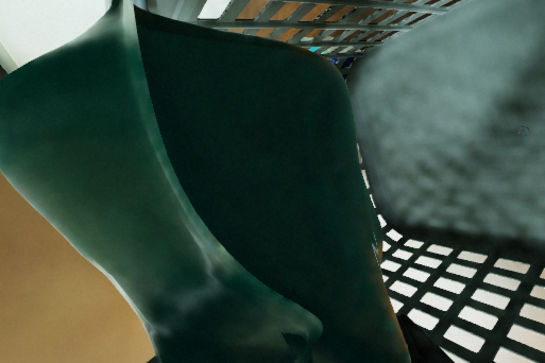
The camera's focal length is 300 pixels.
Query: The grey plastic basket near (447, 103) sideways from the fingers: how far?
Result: Looks like 13.1 cm right.
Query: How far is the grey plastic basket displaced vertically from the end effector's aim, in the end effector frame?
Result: 5.1 cm up in the wrist view.
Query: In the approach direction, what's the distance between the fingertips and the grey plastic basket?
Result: 22.8 cm from the fingertips.
